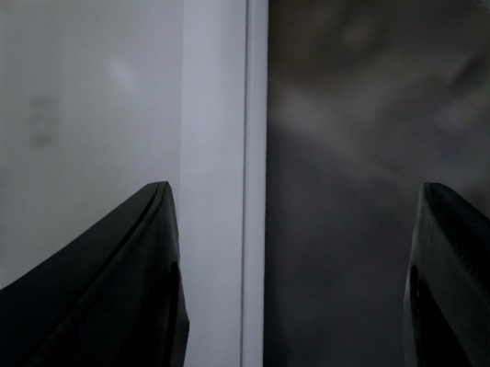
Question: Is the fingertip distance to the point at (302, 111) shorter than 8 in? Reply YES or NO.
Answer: YES

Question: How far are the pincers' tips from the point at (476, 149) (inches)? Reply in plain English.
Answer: About 4.0 in from the point at (476, 149).

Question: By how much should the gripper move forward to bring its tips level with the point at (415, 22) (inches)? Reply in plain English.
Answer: 3.9 in forward.

